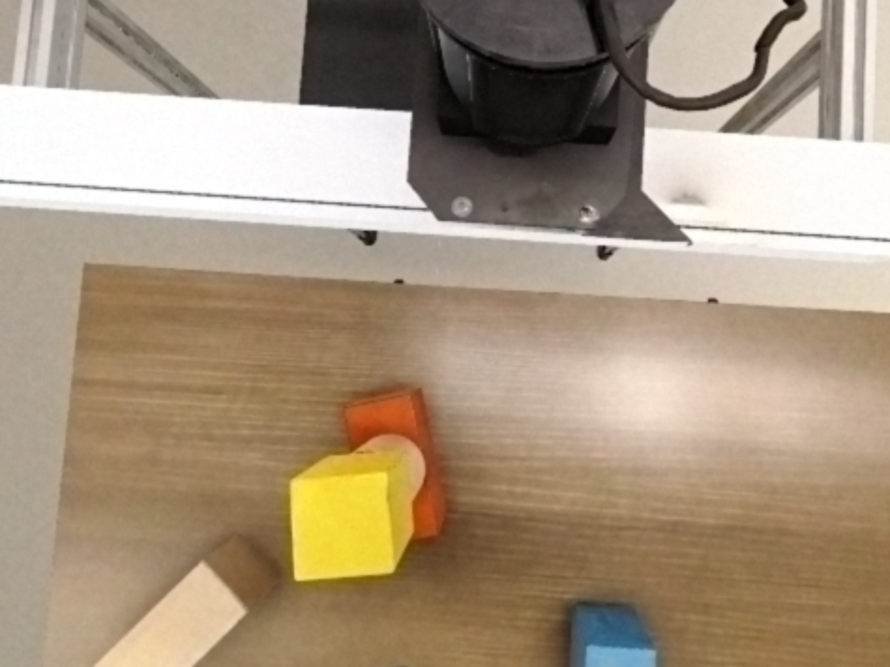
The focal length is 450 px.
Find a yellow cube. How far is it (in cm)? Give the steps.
Pixel: (355, 508)
Edge pixels: (347, 455), (356, 576)
Span in pixels = √((356 − 347)² + (576 − 455)²) = 121 px
Actual span ≈ 3.7 cm
Distance from the camera = focal length × actual span / span in pixels = 450 × 3.7 / 121 = 13.8 cm
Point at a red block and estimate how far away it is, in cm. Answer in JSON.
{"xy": [426, 516], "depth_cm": 19.0}
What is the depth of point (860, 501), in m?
0.220
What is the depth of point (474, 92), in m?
0.183
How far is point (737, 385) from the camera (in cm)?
22.3
